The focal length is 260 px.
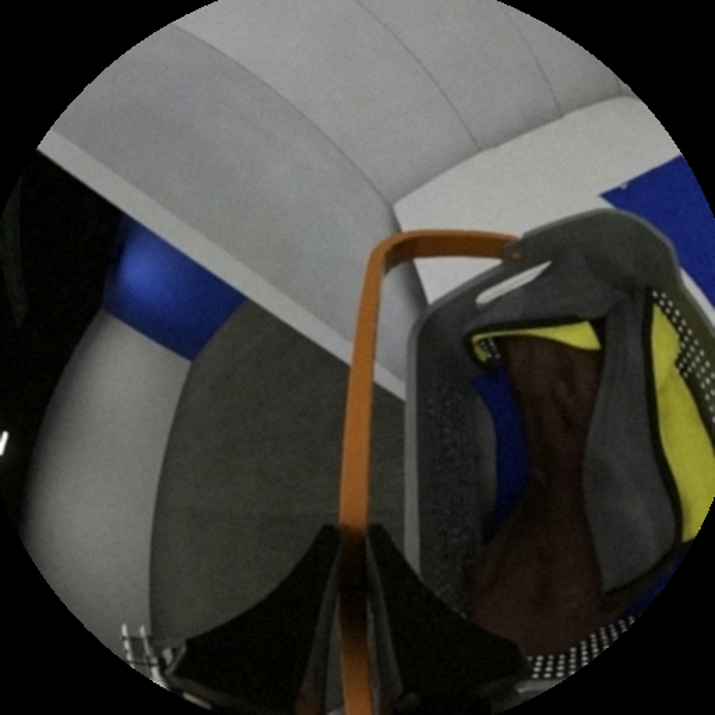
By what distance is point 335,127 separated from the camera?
61.3cm

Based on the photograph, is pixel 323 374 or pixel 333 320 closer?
pixel 333 320

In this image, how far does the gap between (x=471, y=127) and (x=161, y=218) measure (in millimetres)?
960

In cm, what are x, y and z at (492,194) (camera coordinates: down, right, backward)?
(-40.4, 33.5, -51.1)

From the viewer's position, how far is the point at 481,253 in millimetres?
200

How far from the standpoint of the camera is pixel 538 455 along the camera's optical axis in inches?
7.46

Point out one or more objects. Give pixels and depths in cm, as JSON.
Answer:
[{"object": "grey yellow cloth", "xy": [651, 388], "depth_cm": 9.3}]

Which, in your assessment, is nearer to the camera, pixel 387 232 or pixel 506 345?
pixel 506 345

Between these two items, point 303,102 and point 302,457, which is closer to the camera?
point 303,102

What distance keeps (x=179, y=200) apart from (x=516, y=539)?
0.380m

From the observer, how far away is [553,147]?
1.391ft

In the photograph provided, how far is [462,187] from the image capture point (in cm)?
60.2

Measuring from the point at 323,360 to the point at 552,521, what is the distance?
1905 mm

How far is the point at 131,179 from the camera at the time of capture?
0.357 ft

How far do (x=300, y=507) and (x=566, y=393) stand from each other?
1.640m

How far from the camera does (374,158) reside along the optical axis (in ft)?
2.314

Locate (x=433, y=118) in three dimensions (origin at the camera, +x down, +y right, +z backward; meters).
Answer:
(-0.770, 0.245, -0.576)

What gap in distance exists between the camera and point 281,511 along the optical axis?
1.525 metres
